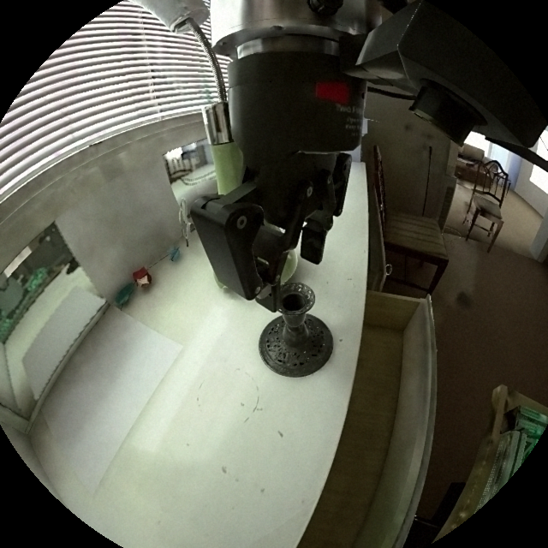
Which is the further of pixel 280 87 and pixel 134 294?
pixel 134 294

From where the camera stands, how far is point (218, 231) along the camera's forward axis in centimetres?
8.5

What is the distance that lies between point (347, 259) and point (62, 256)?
50.6cm

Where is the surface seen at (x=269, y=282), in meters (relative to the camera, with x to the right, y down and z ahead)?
(-0.003, 0.006, 0.135)

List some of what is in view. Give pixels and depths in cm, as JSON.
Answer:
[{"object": "dining chair", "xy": [422, 245], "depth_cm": 100.2}]

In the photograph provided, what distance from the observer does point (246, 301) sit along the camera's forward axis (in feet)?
1.061

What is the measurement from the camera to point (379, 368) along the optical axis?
0.431 metres

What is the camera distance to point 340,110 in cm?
7.1

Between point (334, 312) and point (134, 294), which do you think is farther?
point (134, 294)

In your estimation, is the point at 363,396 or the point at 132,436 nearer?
the point at 132,436

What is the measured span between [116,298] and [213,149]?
33.2cm

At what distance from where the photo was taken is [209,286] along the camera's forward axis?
35.7cm

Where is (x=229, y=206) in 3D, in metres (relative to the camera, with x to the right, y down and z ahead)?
(-0.018, -0.027, 0.084)

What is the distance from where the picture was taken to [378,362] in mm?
443

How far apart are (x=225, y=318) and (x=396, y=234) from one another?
1.145 m

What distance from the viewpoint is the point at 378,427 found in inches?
13.06

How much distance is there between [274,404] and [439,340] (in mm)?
1342

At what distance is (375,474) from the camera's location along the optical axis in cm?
25.6
